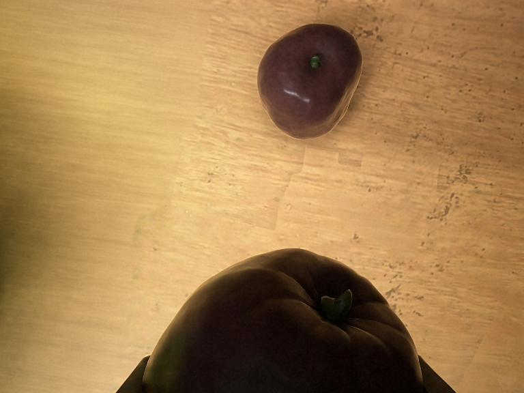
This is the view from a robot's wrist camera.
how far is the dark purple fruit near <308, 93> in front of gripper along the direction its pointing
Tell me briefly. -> 131 millimetres from the fingertips.
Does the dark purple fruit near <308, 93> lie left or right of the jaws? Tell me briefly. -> Should be right.
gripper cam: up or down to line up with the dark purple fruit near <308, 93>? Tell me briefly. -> Up, in its own frame.
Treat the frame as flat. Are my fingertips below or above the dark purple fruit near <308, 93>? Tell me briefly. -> The fingertips appear below the dark purple fruit near <308, 93> in the frame.
